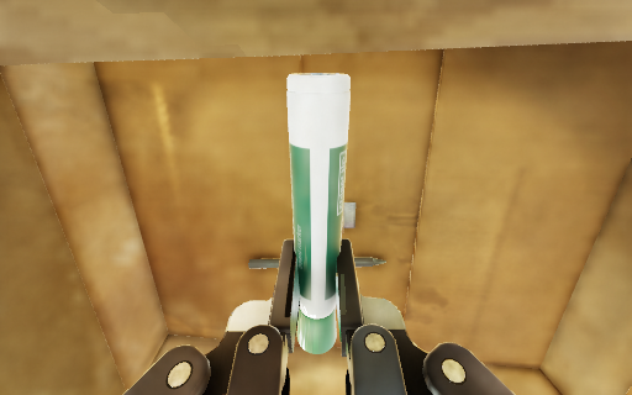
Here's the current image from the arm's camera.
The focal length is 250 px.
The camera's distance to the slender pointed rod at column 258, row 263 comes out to 0.26 metres.
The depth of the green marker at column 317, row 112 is 0.06 metres.
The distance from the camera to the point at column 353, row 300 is 0.08 metres.
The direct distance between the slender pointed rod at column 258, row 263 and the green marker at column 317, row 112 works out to 0.22 metres.
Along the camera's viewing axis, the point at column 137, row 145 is 0.23 metres out.
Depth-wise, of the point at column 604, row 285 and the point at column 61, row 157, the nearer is the point at column 61, row 157.
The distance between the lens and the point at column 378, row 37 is 0.11 metres.
